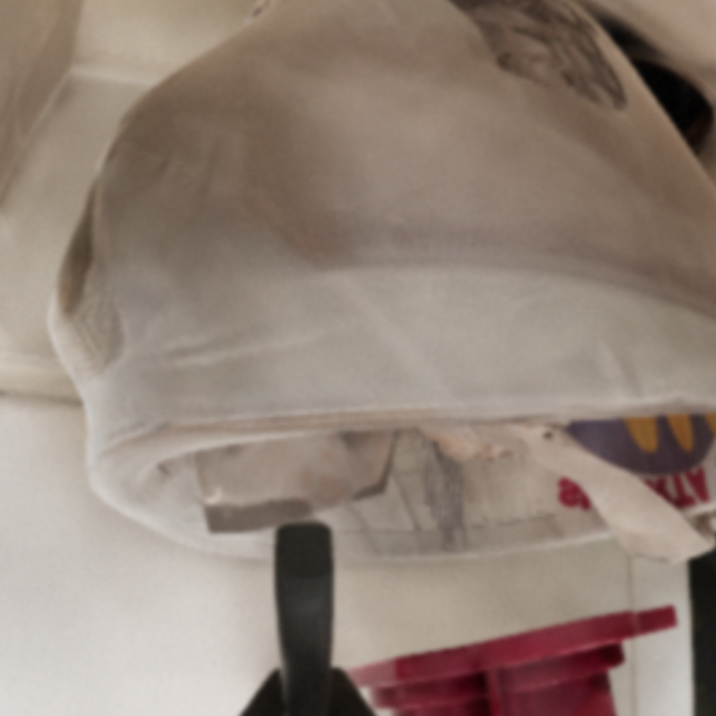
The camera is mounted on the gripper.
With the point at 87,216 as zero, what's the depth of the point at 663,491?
0.111 m
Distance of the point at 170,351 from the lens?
0.140 m
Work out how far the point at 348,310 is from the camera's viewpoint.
0.127 m
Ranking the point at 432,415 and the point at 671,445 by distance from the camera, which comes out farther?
the point at 671,445
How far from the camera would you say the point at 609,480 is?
0.245 m
